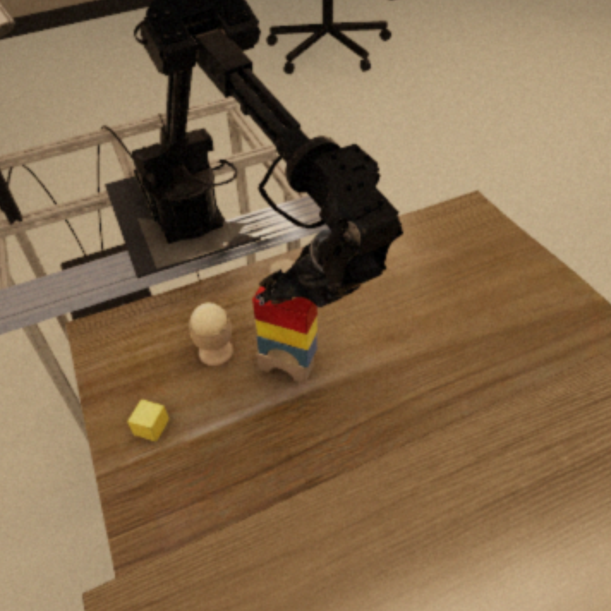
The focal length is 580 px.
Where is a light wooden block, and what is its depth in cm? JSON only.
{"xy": [285, 362], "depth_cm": 64.9}
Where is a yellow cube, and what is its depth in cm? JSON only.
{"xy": [143, 426], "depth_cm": 60.8}
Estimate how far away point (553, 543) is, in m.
0.39
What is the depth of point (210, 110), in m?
1.15
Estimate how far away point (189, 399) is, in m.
0.66
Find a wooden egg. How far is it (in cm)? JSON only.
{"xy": [211, 316], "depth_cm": 64.5}
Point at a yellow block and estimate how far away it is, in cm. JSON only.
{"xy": [302, 342], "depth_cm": 61.2}
